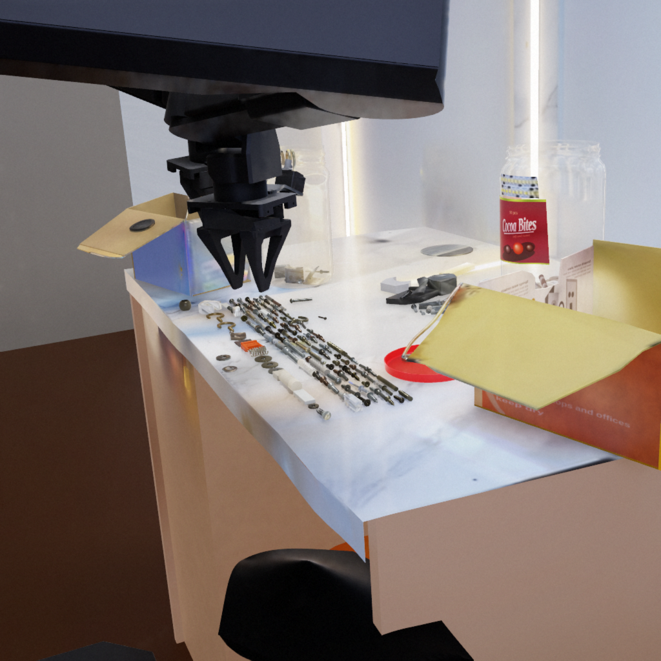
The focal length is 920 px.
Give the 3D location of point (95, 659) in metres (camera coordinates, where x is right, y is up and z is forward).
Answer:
(-0.346, -0.483, 1.354)

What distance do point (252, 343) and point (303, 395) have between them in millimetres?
190

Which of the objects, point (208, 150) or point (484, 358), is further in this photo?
point (208, 150)

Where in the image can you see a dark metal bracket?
[443,282]

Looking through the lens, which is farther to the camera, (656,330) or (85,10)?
(656,330)

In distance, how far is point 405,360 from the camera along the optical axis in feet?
3.43

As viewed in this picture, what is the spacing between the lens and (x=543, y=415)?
850 mm

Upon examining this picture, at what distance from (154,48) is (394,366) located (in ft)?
1.66

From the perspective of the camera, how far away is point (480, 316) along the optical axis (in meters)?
0.84

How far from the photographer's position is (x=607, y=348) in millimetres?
742

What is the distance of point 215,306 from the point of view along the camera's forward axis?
1.31m

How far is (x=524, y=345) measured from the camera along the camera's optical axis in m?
0.79

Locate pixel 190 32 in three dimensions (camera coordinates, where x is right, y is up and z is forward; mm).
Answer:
(-96, 204, 633)

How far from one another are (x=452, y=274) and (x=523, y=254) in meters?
0.29

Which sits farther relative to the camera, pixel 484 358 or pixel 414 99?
pixel 484 358

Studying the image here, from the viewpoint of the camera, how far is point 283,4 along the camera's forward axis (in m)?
0.64

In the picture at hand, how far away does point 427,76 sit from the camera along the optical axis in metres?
0.67

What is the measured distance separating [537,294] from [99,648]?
86.8 cm
